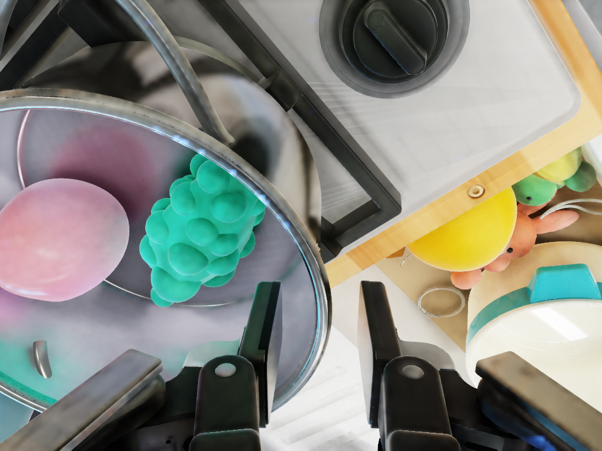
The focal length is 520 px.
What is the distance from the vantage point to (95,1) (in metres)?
0.16

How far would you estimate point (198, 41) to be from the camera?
18.4 cm

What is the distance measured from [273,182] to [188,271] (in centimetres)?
5.4

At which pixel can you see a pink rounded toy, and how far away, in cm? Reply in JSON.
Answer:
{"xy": [36, 228], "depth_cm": 15.8}

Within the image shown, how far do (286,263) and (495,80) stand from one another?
0.10 meters

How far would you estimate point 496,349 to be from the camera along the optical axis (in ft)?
1.29

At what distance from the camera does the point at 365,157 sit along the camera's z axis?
20.1 centimetres

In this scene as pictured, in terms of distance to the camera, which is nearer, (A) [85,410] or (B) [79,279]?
(A) [85,410]

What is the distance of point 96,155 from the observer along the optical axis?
0.615 ft

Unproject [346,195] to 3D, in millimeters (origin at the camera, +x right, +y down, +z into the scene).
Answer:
(19, -12, 215)

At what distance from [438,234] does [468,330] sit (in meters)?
0.11

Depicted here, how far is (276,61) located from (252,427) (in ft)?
0.41

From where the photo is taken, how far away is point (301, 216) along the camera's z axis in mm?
140

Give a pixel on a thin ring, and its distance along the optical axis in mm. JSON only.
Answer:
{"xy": [438, 288], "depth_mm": 382}

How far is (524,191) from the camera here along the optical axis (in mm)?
285

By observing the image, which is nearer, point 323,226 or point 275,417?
point 323,226

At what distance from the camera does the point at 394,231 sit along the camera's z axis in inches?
9.49

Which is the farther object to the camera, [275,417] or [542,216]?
[275,417]

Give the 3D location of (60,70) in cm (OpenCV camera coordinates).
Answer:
(-6.5, -4.2, 14.0)
